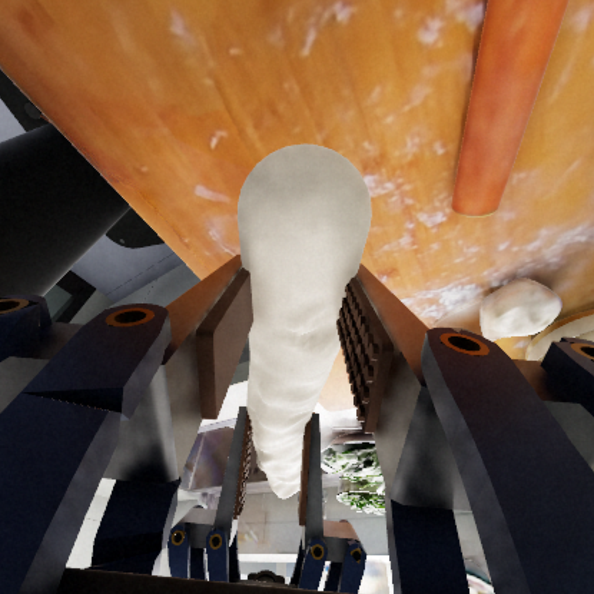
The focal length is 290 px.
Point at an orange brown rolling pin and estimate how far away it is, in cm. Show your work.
Location: (511, 80)
Opposite edges: (475, 72), (537, 94)
Apparent size = sqrt((537 - 475)**2 + (94 - 72)**2) = 66 px
True size ~ 3.3 cm
Distance = focal length * true size / apparent size = 290 * 3.3 / 66 = 14.5 cm
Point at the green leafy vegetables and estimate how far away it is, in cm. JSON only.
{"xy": [359, 501], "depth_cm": 66.6}
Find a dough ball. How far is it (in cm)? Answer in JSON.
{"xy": [500, 315], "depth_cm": 27.0}
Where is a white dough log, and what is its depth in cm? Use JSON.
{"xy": [298, 264], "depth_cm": 7.3}
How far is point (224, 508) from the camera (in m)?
0.147
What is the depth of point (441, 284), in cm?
28.0
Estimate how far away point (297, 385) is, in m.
0.120
